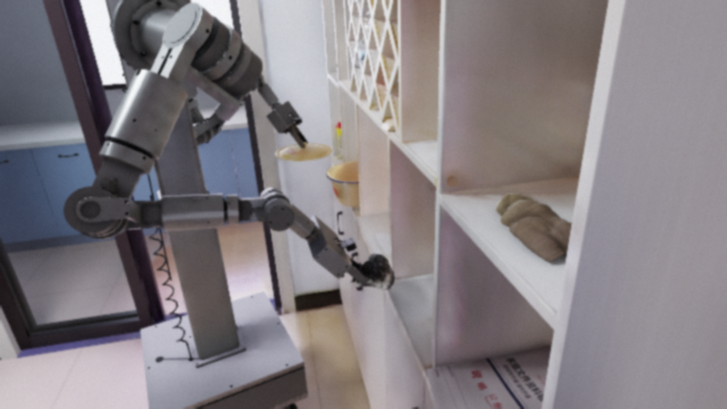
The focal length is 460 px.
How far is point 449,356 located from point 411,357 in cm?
14.5

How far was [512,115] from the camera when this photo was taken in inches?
30.37

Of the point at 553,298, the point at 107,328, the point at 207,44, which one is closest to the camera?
the point at 553,298

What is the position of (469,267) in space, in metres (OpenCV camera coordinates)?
(0.202, 0.120, 0.878)

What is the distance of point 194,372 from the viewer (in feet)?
5.442

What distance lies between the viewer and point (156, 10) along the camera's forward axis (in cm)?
105.7

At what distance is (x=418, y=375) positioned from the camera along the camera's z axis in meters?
1.036

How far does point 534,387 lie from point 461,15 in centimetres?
68.9

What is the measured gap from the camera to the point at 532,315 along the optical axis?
37.71 inches

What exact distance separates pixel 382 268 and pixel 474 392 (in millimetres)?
365

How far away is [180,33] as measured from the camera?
2.895ft

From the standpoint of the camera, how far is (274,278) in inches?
101.76

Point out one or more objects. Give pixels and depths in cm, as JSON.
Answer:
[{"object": "pot lid", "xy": [317, 152], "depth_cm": 181.2}, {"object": "cabinet door", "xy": [374, 351], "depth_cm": 163.4}, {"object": "yellow enamel pot", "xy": [349, 195], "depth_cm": 169.2}]

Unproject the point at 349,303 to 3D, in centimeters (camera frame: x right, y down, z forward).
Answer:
(-6.9, 48.1, 223.7)

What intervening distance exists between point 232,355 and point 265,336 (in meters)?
0.144

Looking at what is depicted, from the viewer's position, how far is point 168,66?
86.4 centimetres

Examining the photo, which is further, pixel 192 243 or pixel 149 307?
pixel 149 307

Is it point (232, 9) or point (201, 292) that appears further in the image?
point (232, 9)
